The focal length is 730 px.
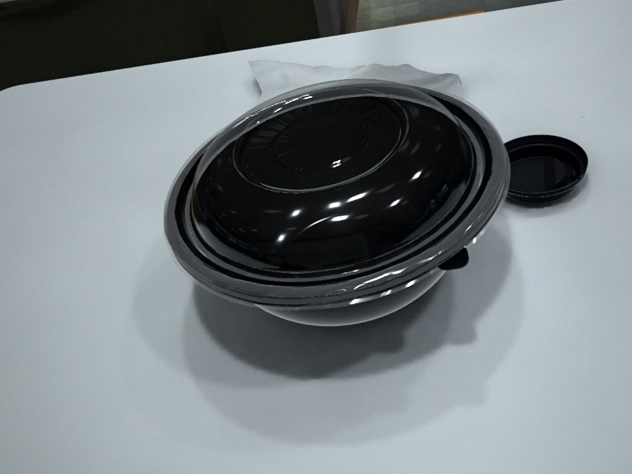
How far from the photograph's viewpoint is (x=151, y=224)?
718 millimetres

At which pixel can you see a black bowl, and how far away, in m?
(182,194), 0.574 m

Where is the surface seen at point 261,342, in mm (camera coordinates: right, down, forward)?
(-42, 83, 570)

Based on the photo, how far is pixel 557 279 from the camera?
21.90 inches

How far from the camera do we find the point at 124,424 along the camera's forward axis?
537mm

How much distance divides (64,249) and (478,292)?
405mm

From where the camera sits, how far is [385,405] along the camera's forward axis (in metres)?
0.503

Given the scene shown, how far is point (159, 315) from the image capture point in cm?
61.7

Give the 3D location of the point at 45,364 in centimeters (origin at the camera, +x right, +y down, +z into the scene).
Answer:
(-22.6, 10.7, 60.1)

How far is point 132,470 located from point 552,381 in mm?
294

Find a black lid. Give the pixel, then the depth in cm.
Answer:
(535, 178), 64.6 cm

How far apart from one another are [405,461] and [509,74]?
471 mm

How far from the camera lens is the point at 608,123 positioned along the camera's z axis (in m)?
0.686

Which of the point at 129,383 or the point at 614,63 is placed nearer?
the point at 129,383

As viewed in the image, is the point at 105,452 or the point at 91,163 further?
the point at 91,163

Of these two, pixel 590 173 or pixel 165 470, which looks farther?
pixel 590 173

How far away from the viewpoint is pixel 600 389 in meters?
0.479

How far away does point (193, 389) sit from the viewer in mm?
549

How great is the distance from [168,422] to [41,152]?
0.477m
